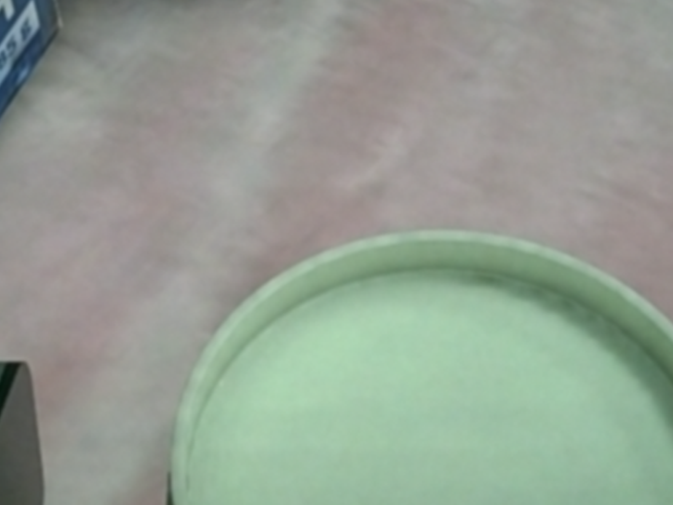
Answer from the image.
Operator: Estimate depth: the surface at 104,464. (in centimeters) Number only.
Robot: 25.4
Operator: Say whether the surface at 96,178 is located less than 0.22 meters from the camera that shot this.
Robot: No.
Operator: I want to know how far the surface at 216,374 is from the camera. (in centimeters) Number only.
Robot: 13.7
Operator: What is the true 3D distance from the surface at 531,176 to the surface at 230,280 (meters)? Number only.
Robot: 0.067
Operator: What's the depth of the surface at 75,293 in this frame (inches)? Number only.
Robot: 10.9
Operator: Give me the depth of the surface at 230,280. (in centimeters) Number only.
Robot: 28.1
